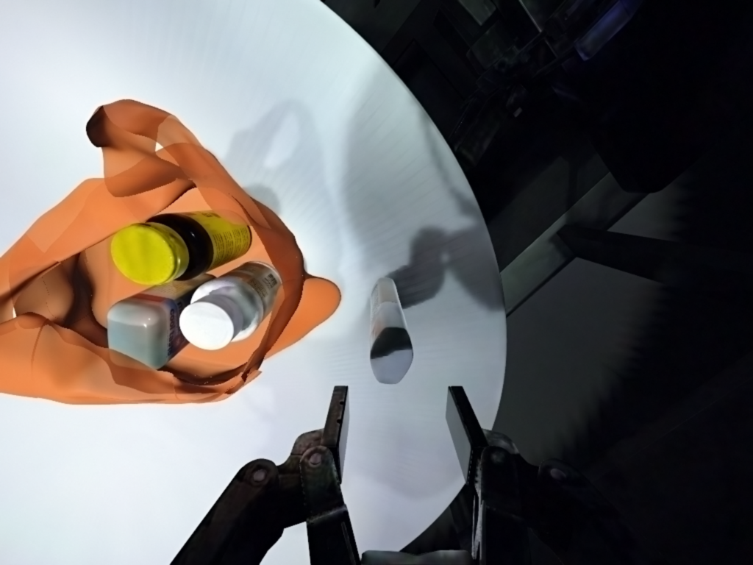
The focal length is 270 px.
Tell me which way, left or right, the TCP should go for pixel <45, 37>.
left
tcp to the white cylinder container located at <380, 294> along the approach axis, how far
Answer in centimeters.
10.6 cm
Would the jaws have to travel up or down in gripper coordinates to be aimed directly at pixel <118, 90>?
up
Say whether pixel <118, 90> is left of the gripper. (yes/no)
yes
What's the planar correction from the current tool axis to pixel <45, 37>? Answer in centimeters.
28.8 cm left and 23.2 cm up
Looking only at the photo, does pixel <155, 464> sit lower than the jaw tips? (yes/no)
yes
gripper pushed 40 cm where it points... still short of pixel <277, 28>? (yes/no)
no
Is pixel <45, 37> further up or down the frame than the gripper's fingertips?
up
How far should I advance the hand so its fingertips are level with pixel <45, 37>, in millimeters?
155 mm
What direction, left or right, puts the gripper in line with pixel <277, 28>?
left
